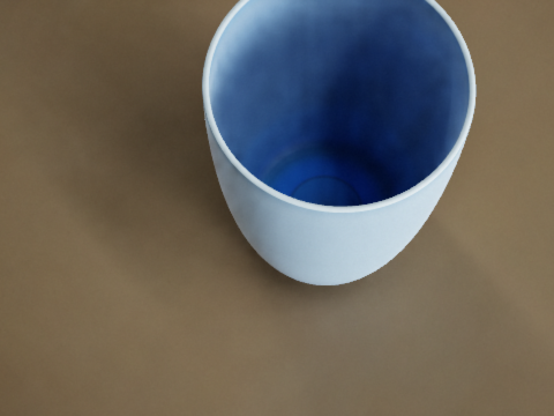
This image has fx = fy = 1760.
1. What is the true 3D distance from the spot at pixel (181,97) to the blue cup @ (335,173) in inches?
2.4 inches
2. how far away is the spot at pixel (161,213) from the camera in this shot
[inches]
23.6 inches
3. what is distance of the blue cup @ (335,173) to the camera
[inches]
23.7 inches
